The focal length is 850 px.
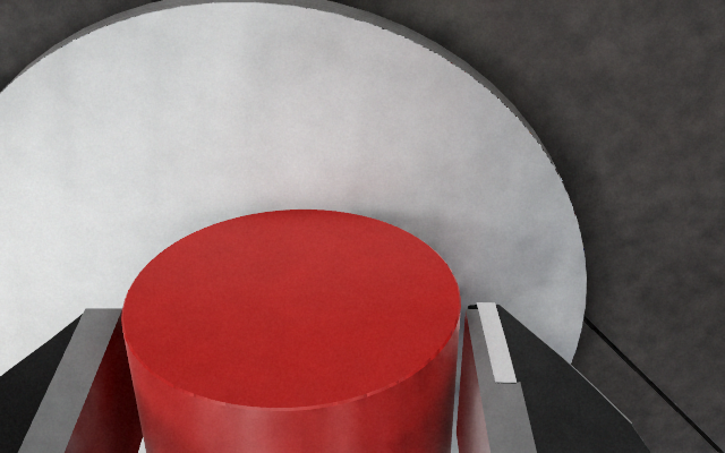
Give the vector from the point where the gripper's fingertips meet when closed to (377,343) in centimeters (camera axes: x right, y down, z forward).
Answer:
(1.3, -0.6, -2.8)

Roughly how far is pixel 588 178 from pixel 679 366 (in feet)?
0.17

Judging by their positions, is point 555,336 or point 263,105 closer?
point 263,105

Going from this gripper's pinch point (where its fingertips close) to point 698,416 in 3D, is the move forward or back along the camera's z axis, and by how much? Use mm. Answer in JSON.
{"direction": "forward", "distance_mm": 40}

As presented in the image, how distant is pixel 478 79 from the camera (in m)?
0.14

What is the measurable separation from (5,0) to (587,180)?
10.5 centimetres

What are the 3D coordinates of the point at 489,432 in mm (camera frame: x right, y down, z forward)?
(17, 27, 113)

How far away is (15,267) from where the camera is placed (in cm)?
15.8

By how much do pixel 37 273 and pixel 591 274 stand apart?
106 mm

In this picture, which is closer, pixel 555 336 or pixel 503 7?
pixel 503 7

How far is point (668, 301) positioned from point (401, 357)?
0.08 m

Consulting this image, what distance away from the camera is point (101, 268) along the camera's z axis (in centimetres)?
15.8

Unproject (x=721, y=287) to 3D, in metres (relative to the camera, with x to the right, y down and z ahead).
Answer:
(0.071, 0.012, 0.169)

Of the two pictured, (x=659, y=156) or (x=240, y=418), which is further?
(x=659, y=156)

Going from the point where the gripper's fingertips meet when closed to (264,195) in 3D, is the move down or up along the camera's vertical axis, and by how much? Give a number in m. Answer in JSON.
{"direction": "up", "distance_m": 0.028}

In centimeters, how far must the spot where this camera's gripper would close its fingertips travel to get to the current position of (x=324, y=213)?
2.6

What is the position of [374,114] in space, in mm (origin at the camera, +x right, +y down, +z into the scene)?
(2, -19, 142)

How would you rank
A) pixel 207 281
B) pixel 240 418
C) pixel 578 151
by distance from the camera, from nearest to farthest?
1. pixel 240 418
2. pixel 207 281
3. pixel 578 151

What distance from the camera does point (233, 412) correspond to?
0.11 m

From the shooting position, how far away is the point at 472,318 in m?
0.14

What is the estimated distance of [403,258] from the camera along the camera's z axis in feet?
0.45

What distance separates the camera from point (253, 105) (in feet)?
0.46

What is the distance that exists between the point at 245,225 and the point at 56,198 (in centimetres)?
3.5

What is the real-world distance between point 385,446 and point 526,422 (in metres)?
0.02

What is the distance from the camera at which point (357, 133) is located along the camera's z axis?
0.14m

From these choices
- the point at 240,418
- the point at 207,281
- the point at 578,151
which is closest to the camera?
the point at 240,418

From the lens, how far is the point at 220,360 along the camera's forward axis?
116mm
